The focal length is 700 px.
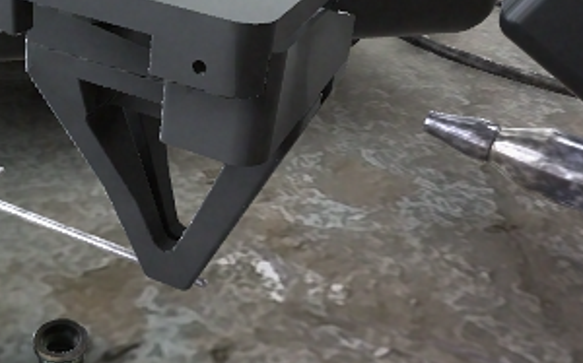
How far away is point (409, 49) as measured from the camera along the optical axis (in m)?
0.504

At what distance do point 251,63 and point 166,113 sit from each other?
0.021 metres

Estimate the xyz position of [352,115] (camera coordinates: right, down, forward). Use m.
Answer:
(0.034, -0.037, 0.398)

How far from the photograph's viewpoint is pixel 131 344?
0.741 feet

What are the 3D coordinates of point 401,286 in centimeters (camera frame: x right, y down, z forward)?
(4.2, 4.0, 27.7)

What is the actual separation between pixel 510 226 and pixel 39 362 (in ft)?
0.702

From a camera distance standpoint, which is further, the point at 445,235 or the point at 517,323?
the point at 445,235

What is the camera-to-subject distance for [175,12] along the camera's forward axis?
0.357ft

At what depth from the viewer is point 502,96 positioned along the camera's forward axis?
0.457 meters

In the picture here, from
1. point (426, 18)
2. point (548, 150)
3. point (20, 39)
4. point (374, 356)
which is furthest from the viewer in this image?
point (426, 18)

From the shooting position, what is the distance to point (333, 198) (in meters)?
0.321

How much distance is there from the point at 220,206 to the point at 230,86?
0.063m

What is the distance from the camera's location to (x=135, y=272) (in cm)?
25.5

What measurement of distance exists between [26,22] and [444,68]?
15.45 inches

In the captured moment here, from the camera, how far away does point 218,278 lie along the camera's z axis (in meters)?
0.261

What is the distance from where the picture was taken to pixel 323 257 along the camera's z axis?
0.930 feet

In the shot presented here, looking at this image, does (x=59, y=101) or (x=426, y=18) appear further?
(x=426, y=18)
